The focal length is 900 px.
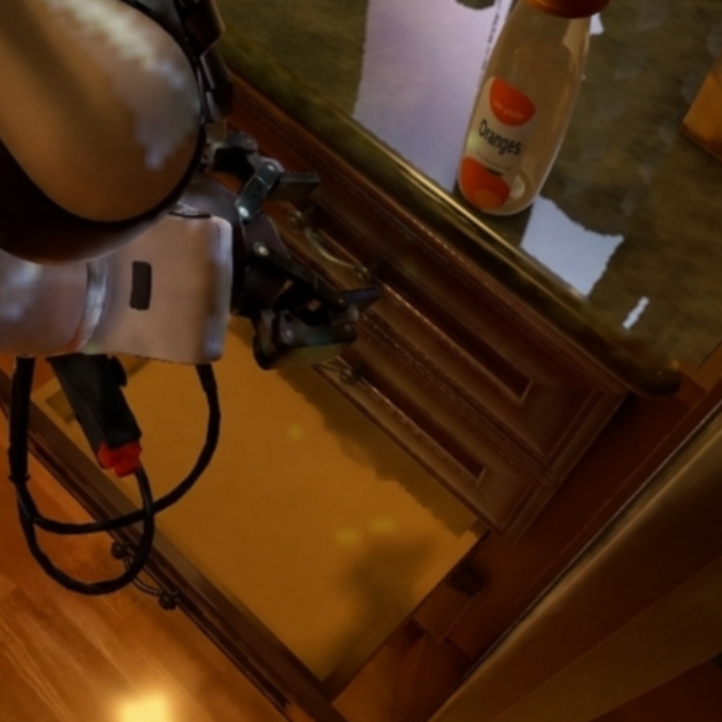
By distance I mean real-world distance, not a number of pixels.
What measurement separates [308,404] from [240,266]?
0.622m

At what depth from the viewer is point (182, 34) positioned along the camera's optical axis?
281 millimetres

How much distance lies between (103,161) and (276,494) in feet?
2.545

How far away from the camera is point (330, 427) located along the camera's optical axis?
1.065m

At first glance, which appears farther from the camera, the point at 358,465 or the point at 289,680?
the point at 358,465

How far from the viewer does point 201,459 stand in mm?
468

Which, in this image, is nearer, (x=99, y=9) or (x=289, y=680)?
(x=99, y=9)

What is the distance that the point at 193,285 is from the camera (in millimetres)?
382

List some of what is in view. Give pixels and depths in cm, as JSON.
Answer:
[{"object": "juice bottle", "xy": [503, 112], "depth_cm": 53.8}]

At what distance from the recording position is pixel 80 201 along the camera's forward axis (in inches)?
10.72

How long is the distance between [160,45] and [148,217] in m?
0.052

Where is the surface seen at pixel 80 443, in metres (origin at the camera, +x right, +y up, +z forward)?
(-0.296, -0.088, 0.958)

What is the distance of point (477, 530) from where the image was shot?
37.45 inches

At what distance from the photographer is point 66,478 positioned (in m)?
0.992

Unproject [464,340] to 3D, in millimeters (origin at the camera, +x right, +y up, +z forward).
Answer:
(84, 16, 735)

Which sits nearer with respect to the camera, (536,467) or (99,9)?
(99,9)

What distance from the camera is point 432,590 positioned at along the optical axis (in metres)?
0.926

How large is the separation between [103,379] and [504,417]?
37.0cm
